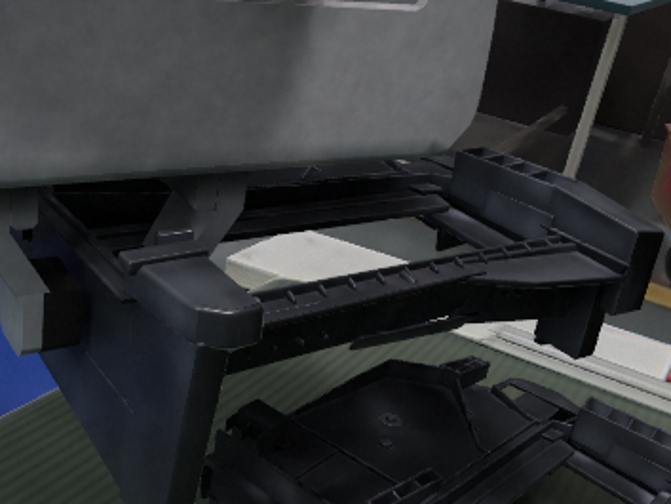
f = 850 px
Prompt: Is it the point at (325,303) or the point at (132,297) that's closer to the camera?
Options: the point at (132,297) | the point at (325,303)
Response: the point at (132,297)

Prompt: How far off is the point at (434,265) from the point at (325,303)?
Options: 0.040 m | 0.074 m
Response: 0.040 m

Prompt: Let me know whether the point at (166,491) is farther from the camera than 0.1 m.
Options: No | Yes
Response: Yes

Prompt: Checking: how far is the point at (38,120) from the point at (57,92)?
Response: 0.007 m

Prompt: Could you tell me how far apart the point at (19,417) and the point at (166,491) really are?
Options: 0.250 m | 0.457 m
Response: 0.250 m

